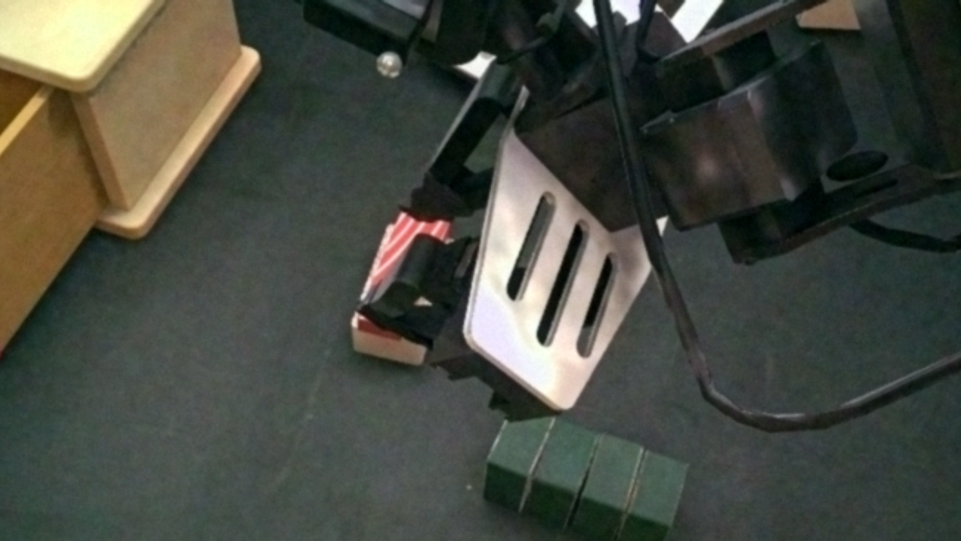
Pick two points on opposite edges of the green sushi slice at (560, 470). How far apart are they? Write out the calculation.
Real size ≈ 5.0 cm
Opposite edges: (541, 519), (579, 425)
Apparent size = √((579 − 541)² + (519 − 425)²) = 101 px
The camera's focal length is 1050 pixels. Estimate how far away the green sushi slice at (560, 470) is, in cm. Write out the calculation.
Distance = focal length × real size / apparent size = 1050 × 5.0 / 101 = 52.0 cm
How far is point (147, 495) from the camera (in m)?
0.48
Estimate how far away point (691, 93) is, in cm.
25.7
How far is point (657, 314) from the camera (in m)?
0.59
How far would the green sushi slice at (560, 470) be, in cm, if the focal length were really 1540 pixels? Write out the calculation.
Distance = focal length × real size / apparent size = 1540 × 5.0 / 101 = 76.2 cm
